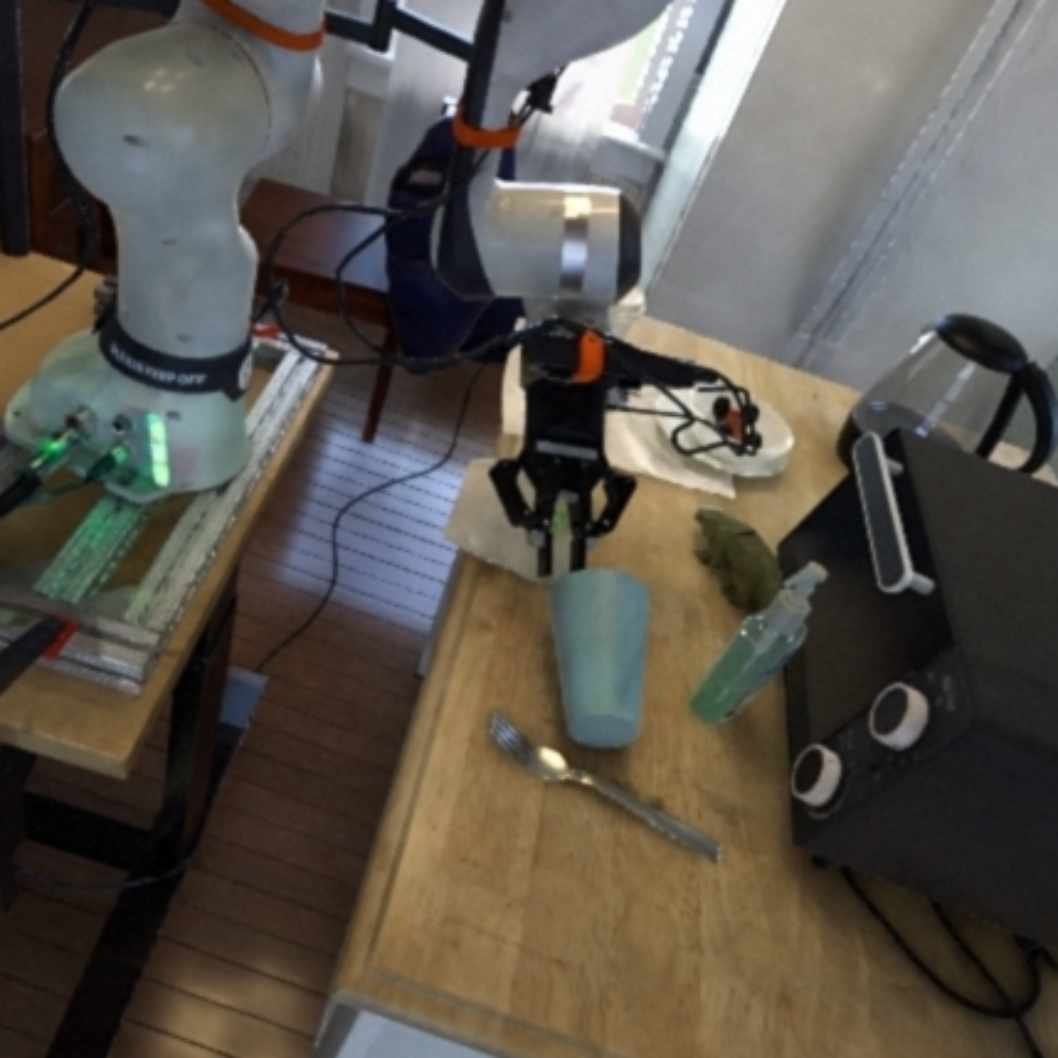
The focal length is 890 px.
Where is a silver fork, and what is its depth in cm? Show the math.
Location: (548, 763)
Edges: (488, 726), (717, 861)
Span in pixels = √((717 − 488)² + (861 − 726)²) = 266 px
Real span ≈ 19.9 cm
Distance from the camera = focal length × real span ÷ span in pixels = 890 × 19.9 ÷ 266 = 66.6 cm
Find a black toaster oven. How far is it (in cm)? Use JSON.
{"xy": [1019, 728], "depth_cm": 56.5}
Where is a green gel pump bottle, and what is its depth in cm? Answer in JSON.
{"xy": [736, 691], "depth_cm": 73.9}
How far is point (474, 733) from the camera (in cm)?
70.0
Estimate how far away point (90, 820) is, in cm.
139.4
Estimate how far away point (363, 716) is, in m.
1.747
